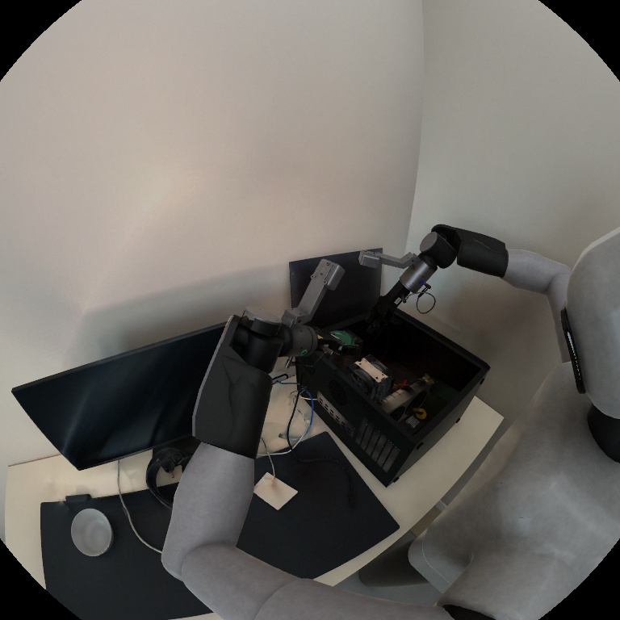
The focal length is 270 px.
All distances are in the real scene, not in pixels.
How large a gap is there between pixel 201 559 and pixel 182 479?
0.10 metres

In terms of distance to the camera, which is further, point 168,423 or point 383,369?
point 383,369

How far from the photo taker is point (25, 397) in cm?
27.9

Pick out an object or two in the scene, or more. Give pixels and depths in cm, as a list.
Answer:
- black cable (352, 498): 50.8 cm
- white bowl (101, 526): 33.6 cm
- white rectangular slab (278, 492): 51.9 cm
- black desk mat (320, 529): 44.4 cm
- black headphones (151, 469): 49.2 cm

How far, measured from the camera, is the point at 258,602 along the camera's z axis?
11.3 cm

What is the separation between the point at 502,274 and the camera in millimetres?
481

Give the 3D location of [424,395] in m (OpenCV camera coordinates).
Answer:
(0.303, 0.226, 0.636)

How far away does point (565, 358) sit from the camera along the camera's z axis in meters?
0.30

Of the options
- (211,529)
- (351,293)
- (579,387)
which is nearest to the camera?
(579,387)

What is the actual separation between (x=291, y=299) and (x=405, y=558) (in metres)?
0.70

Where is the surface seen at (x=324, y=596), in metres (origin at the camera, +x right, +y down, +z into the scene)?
(0.011, 0.214, 0.115)

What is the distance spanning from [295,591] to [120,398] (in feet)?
1.57

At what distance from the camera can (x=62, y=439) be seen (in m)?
0.36

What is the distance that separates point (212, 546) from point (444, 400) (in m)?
0.65

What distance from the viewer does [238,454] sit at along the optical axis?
277 mm

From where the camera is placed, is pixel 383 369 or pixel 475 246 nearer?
pixel 475 246

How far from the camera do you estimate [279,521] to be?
0.46m

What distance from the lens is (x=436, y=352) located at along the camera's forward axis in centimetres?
72.7
